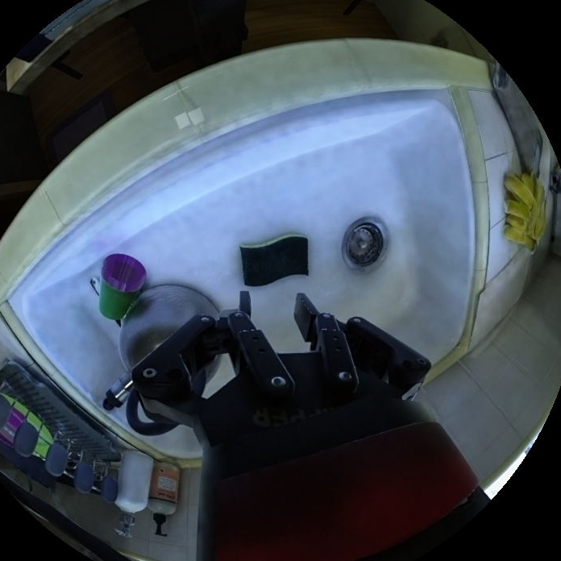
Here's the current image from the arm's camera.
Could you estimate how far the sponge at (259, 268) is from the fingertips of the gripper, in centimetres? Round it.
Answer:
20 cm
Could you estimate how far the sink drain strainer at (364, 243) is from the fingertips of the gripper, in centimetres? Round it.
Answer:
32 cm
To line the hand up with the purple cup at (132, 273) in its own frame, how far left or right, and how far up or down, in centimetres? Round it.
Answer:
left 22 cm; down 4 cm
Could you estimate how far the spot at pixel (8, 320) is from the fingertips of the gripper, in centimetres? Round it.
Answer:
41 cm
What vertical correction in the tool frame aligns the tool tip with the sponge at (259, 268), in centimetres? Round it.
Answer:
down 3 cm
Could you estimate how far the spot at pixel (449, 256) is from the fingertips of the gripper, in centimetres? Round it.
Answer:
37 cm
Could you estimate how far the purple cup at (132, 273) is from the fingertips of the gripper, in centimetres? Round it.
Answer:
30 cm
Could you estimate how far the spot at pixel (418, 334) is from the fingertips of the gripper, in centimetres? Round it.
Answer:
43 cm
